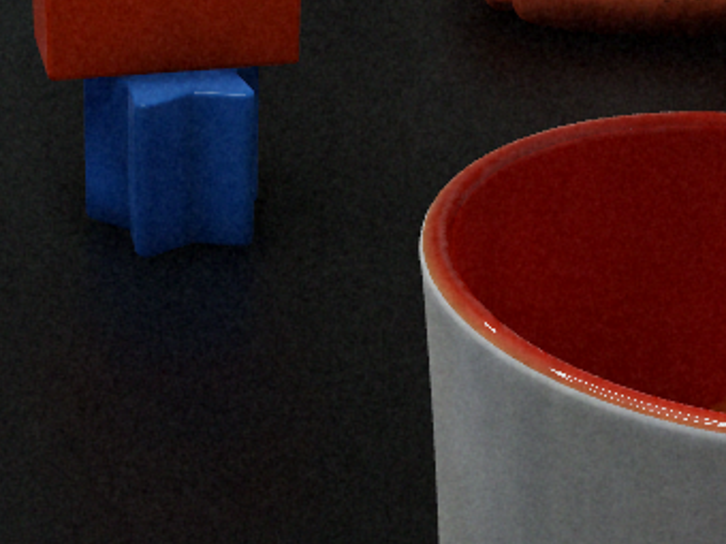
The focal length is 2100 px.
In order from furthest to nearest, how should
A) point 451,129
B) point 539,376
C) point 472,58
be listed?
point 472,58 → point 451,129 → point 539,376

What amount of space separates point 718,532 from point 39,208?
305 millimetres

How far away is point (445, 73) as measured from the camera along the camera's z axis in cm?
60.3

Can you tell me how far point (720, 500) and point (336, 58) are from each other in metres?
0.384

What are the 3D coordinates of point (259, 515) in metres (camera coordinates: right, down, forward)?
(-0.020, 0.047, 0.406)

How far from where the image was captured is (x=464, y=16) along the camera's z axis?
64.4 centimetres

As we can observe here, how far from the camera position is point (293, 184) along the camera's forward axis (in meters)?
0.535

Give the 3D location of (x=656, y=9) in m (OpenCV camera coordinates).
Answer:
(0.087, -0.078, 0.625)

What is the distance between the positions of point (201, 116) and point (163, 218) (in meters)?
0.026

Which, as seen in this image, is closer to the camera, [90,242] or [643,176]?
[643,176]

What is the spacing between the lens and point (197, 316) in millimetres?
473

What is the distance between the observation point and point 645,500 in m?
0.243

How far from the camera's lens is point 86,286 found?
1.585 ft

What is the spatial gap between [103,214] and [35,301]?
41mm

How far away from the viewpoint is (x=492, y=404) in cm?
25.4

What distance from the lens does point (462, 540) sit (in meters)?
0.275

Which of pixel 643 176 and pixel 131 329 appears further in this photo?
pixel 131 329
